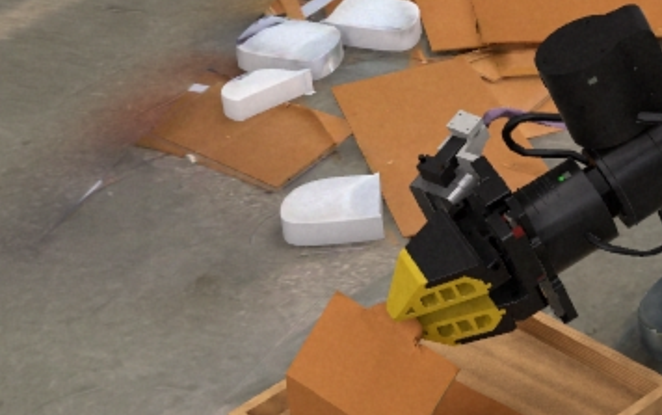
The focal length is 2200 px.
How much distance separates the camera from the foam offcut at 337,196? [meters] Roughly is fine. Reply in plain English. Roughly 1.6 meters.
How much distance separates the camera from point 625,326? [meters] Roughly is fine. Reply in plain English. Roughly 1.5 meters.
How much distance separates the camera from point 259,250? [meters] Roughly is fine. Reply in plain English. Roughly 1.6 meters.
